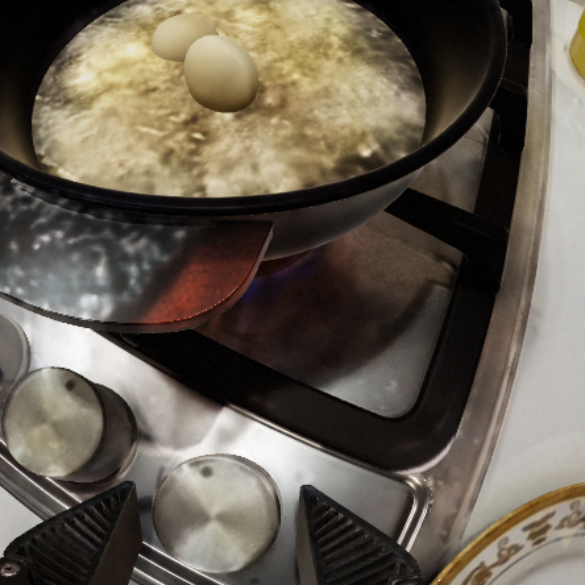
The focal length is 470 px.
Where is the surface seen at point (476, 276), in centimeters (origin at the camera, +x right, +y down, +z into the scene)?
(7.7, -0.4, 18.9)

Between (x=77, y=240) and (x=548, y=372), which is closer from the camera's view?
(x=77, y=240)

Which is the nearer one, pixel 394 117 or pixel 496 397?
pixel 394 117

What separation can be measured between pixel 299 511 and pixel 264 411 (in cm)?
4.7

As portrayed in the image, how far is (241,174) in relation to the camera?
0.141 meters

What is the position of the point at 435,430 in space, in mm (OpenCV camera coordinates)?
(55, 55, 174)

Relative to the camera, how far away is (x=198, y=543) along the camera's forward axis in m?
0.126

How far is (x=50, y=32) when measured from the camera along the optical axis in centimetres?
15.4

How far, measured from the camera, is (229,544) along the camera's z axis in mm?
127

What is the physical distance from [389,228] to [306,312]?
58 mm

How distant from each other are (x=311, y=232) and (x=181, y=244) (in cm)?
4.1

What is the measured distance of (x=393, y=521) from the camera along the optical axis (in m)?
0.165

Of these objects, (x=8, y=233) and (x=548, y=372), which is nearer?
(x=8, y=233)

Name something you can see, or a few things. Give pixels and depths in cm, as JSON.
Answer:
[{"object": "black frying pan", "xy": [100, 220], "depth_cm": 8.3}, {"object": "burner knob", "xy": [190, 510], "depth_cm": 13.0}, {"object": "stove component", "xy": [455, 351], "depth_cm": 18.7}]

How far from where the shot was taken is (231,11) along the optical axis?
0.580ft

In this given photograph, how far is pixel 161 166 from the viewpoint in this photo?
0.141 metres

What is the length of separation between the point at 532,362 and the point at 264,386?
11.9 cm

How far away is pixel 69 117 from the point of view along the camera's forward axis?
0.147 meters
